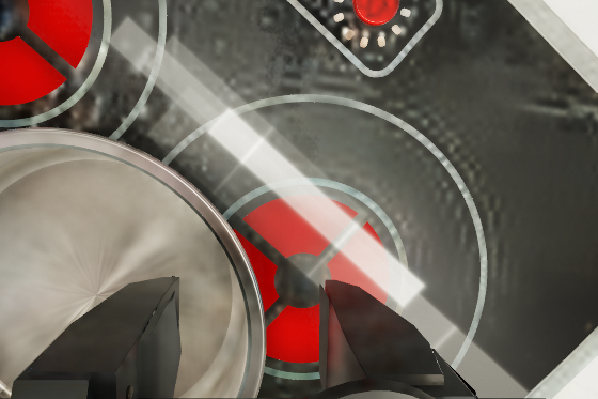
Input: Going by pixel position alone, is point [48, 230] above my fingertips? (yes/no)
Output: Yes.
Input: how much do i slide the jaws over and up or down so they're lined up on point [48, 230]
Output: Move 5.7 cm to the left and 1.9 cm up.
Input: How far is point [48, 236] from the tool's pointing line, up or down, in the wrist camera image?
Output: A correction of 1.7 cm up.
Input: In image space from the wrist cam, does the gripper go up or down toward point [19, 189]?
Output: Should be up.
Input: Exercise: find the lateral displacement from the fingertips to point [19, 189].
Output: 6.5 cm to the left, more or less.
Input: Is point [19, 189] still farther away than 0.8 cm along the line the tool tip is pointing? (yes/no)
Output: Yes
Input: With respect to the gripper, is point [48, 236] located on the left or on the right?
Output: Should be left.
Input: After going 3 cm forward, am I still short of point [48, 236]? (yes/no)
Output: No
